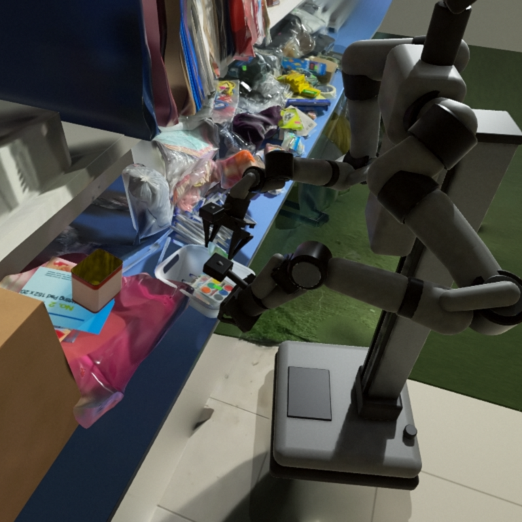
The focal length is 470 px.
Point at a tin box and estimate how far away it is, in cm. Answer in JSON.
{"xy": [100, 266], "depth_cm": 110.7}
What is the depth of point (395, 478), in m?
1.504
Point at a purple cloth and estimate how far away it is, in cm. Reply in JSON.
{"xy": [255, 123], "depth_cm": 163.7}
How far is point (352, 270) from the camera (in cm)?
71.7
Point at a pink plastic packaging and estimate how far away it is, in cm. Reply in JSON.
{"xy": [121, 354], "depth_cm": 102.3}
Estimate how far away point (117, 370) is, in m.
1.010
